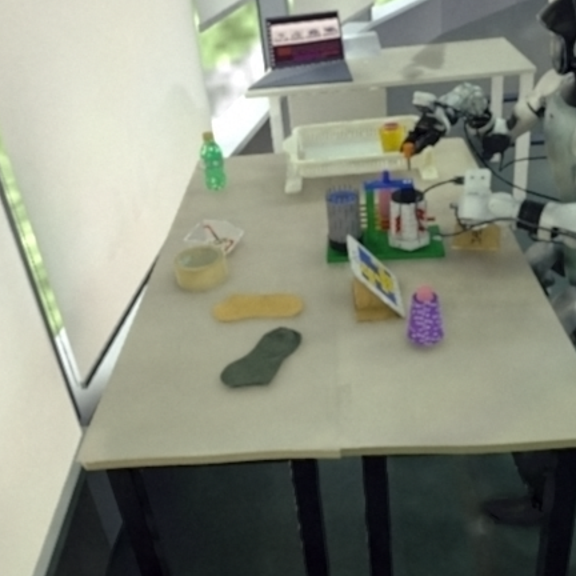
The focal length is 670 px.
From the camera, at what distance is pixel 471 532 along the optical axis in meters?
1.761

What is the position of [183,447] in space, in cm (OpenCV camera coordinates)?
(-15.8, 24.0, 104.0)

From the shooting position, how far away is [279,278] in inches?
55.76

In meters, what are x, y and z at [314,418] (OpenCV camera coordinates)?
(0.041, 0.201, 1.061)

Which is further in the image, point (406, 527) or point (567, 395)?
point (406, 527)

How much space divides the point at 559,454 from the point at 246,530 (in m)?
1.049

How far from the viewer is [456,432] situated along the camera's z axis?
3.292ft

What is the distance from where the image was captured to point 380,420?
104.1 centimetres

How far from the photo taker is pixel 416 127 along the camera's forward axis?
4.611ft

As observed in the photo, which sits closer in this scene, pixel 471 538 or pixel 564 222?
pixel 564 222

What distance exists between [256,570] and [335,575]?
0.198 m

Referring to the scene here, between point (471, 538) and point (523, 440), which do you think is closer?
point (523, 440)

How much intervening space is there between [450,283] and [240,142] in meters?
1.958

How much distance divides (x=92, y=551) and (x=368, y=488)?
926 mm

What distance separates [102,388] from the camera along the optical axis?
1702 millimetres

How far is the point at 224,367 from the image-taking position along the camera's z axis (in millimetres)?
1189

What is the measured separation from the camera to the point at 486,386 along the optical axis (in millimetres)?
1078
